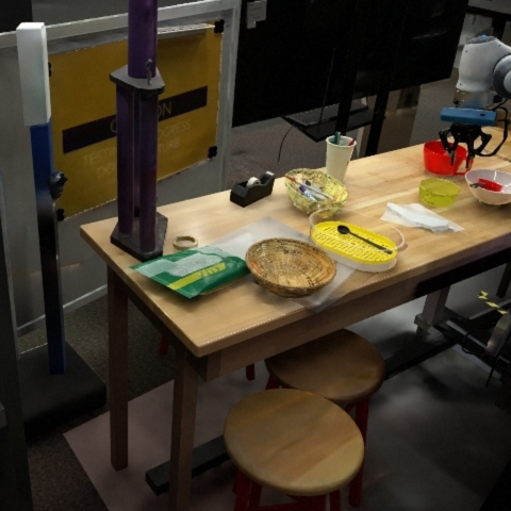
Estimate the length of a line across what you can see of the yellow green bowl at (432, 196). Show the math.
Actual span ≈ 12.4 cm
Opposite edges: (419, 193), (458, 193)
Span in pixels = 458 − 419 = 39 px
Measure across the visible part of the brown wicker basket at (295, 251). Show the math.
Actual span ≈ 21.4 cm
Opposite edges: (244, 258), (334, 278)
Span in pixels = √((334 − 244)² + (278 − 258)²) = 92 px
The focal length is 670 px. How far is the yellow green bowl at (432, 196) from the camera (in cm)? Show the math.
Distance from the camera = focal length × actual span ÷ span in pixels = 670 × 12.4 ÷ 39 = 213.0 cm
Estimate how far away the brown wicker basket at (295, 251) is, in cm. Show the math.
Distance from the camera = focal length × actual span ÷ span in pixels = 670 × 21.4 ÷ 92 = 155.8 cm
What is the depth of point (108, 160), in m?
2.544
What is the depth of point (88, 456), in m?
2.347
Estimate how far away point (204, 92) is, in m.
2.794
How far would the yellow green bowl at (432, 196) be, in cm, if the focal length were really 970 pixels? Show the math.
Distance from the camera = focal length × actual span ÷ span in pixels = 970 × 12.4 ÷ 39 = 308.4 cm
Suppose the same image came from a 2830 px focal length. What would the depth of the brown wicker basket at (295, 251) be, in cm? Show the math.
Distance from the camera = focal length × actual span ÷ span in pixels = 2830 × 21.4 ÷ 92 = 658.3 cm
